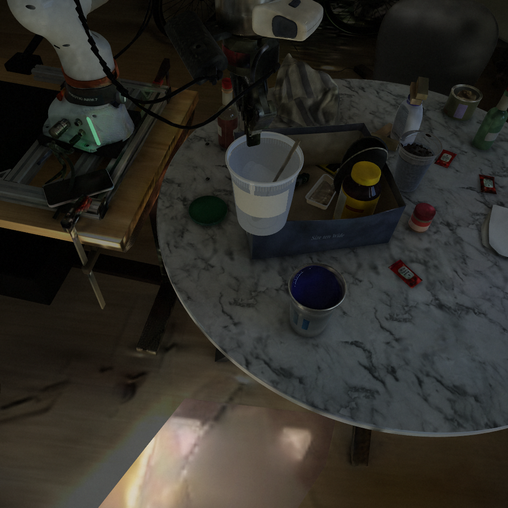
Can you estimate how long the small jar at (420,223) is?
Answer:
about 6.6 centimeters
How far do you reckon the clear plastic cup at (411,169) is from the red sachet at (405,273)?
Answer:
about 25.1 centimeters
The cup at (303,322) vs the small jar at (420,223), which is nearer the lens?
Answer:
the cup
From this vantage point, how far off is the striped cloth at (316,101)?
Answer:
about 114.3 centimeters
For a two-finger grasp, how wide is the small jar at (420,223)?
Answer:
about 4.4 centimeters
